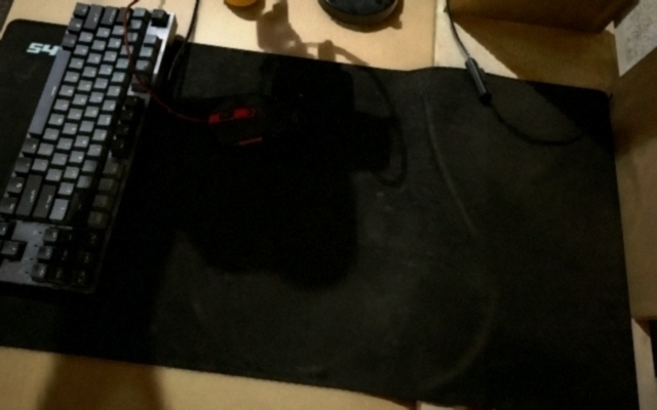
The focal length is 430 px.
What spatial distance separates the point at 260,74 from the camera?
565 millimetres

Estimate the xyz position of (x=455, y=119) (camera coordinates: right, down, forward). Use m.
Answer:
(0.158, -0.107, 0.535)

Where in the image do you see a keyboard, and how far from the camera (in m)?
(59, 183), 0.477 m

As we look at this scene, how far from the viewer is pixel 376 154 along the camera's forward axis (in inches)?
21.21

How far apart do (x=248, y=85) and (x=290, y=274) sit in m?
0.252

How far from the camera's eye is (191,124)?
537 millimetres

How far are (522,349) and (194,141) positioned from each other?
1.458 ft

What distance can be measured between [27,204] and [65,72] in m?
0.168

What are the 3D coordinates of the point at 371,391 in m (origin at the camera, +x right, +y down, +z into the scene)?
(0.045, 0.196, 0.452)

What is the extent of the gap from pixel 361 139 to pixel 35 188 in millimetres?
375

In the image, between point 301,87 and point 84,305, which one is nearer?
point 84,305

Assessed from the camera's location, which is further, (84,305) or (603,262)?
(603,262)

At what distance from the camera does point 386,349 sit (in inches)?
18.26

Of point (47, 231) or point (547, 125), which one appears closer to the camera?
point (47, 231)

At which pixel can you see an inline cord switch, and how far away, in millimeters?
[487,95], 535 millimeters

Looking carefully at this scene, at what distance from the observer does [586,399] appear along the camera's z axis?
448 mm

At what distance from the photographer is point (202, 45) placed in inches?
22.59

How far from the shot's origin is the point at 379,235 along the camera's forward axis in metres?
0.505

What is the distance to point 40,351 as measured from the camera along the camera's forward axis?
0.452 metres
